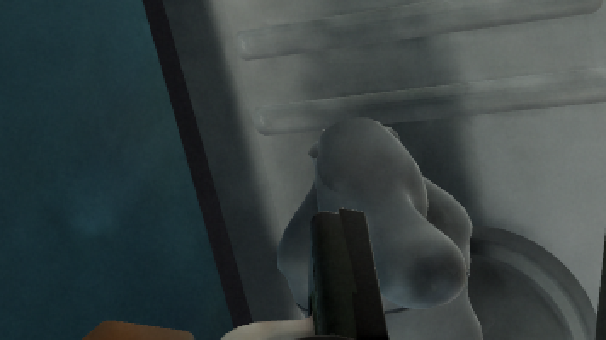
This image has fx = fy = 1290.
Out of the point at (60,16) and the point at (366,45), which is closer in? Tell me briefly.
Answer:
The point at (60,16), I think.
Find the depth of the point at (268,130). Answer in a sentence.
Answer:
It's 30.3 cm away.
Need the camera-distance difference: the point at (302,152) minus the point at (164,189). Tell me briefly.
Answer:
by 5.1 cm
